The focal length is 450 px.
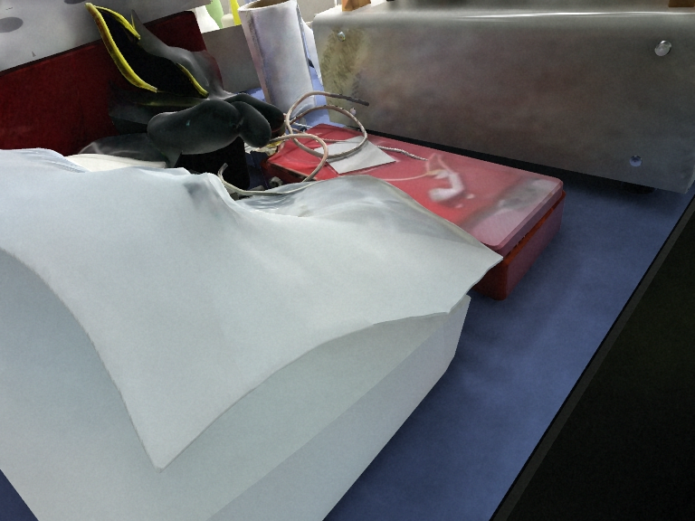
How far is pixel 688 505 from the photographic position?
694mm

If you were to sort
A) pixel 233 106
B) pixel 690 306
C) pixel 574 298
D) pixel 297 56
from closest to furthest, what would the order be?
pixel 574 298
pixel 233 106
pixel 297 56
pixel 690 306

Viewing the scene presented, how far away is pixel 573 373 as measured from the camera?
0.637 feet

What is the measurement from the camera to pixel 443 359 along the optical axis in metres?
0.199

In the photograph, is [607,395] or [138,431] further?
[607,395]

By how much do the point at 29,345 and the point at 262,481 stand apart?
0.099 metres

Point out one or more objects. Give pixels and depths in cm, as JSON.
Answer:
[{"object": "white paper", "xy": [366, 156], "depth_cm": 29.8}, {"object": "dark grey glove", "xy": [202, 123], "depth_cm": 28.3}]

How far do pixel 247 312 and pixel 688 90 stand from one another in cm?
24.1

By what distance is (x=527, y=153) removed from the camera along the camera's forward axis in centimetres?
30.1

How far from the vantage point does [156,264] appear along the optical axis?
0.121m

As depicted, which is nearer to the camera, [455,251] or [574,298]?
[455,251]

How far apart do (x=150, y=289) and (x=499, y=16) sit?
259 millimetres

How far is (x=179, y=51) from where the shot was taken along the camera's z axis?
36.7 centimetres

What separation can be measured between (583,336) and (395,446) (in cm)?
10.0

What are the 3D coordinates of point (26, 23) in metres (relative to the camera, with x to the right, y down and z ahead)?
(-0.223, -0.165, 0.316)

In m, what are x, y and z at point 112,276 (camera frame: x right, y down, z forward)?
(-0.061, 0.004, 0.118)

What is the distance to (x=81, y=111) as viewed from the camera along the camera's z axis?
0.349 metres

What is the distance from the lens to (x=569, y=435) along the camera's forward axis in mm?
920
